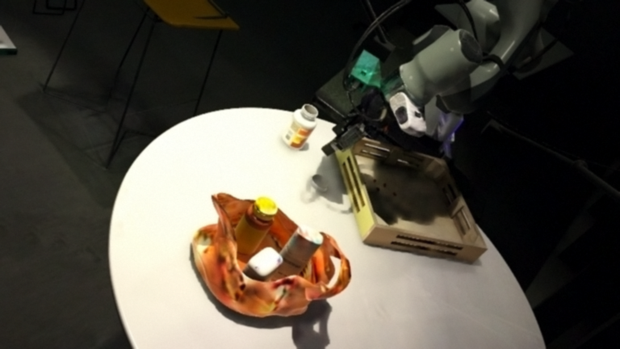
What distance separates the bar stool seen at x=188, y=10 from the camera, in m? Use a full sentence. The z-distance from the camera to the bar stool seen at x=188, y=10 is 2.25 m.
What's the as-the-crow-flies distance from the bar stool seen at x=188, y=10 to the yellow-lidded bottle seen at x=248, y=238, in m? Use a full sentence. Between the bar stool seen at x=188, y=10 and the yellow-lidded bottle seen at x=248, y=238, the distance is 1.55 m.
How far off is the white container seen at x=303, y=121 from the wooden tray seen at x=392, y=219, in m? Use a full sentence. Going straight from the wooden tray seen at x=392, y=219 to the white container seen at x=303, y=121 covers 0.29 m.
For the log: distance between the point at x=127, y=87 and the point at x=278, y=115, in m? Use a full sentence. The real-world distance between the point at x=127, y=87 and the point at x=278, y=115 is approximately 1.78 m.
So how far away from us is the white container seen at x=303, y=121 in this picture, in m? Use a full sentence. Seen from the camera, the white container seen at x=303, y=121 lies at a depth of 1.22 m.
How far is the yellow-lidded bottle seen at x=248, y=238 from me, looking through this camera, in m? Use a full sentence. The camera sees the yellow-lidded bottle seen at x=248, y=238 at a depth of 0.95 m.
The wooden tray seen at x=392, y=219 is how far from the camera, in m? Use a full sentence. The wooden tray seen at x=392, y=219 sits 1.26 m from the camera.
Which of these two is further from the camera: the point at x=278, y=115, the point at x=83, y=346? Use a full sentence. Looking at the point at x=278, y=115 and the point at x=83, y=346, the one further back is the point at x=83, y=346.
